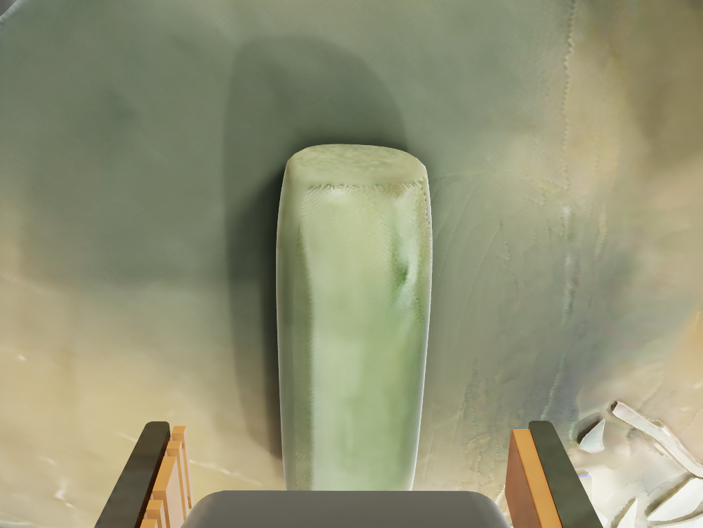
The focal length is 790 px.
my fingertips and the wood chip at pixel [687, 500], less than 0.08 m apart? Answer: No
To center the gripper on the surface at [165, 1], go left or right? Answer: Left
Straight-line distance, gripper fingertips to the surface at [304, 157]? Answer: 0.067 m
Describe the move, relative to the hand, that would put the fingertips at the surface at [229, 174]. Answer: 0.028 m to the left, 0.030 m up, 0.066 m forward
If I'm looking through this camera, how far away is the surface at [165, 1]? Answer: 0.161 m
